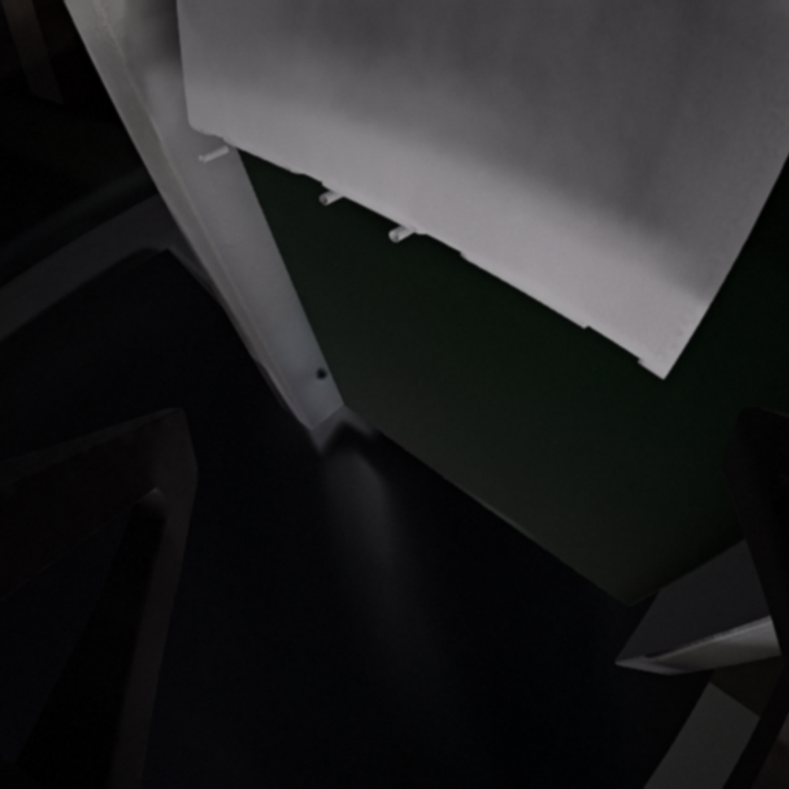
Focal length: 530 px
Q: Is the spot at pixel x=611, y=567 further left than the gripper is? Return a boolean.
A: false
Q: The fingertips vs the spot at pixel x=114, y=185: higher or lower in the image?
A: lower
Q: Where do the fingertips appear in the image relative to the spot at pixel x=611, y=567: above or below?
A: above
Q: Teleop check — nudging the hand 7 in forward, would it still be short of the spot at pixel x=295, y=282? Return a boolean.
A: true
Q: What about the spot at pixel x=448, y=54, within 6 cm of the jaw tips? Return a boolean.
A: false
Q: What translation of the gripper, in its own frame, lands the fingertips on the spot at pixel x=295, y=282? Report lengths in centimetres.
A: left 8.0, down 6.8 and forward 30.6
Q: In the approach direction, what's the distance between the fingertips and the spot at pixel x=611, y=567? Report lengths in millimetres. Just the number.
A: 179
